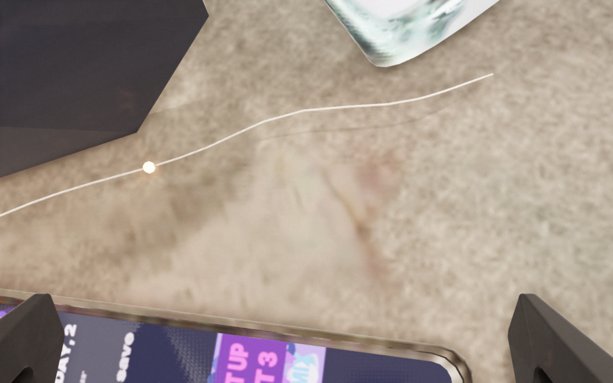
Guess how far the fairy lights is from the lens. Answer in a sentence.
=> From where the picture was taken, the fairy lights are about 16.8 cm away.
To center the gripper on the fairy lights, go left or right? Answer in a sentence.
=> The side of the gripper that the fairy lights is on is the left.
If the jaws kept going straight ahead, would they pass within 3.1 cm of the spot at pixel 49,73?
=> no
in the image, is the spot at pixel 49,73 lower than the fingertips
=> No.
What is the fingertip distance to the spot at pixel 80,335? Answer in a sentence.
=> Measured at the fingertips, my distance to the spot at pixel 80,335 is 5.9 cm.
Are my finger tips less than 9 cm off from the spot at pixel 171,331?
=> yes
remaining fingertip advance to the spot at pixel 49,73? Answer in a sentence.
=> Depth-wise, along the approach, the spot at pixel 49,73 lies in front of the fingers by 4.6 cm.
